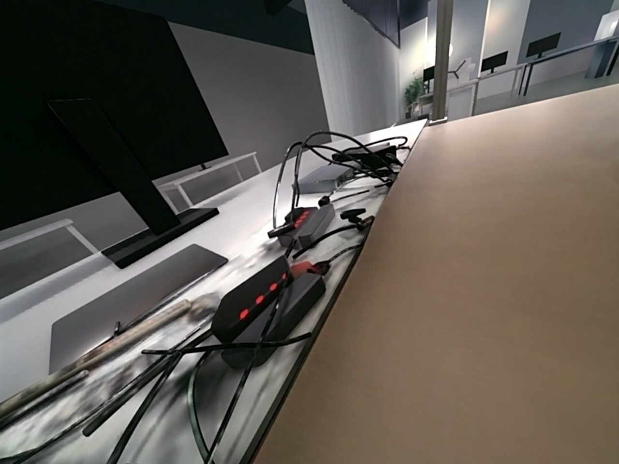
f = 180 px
The distance between the camera and the rod at (67, 374) comes out to 6.2 in.
The spot at pixel (113, 413) is more remote from the camera than the spot at pixel (314, 437) by 1.1 in.
The distance between the lens and the spot at pixel (535, 352) is 3.6 in.
In the real scene, the spot at pixel (314, 437) and the rod at (67, 374) are separated by 8.8 in, point to point.
The spot at pixel (380, 363) appears at a camera distance of 4.1 in.
In the real scene, the spot at pixel (113, 413) and the spot at pixel (40, 134) are separated by 18.8 in, point to point.
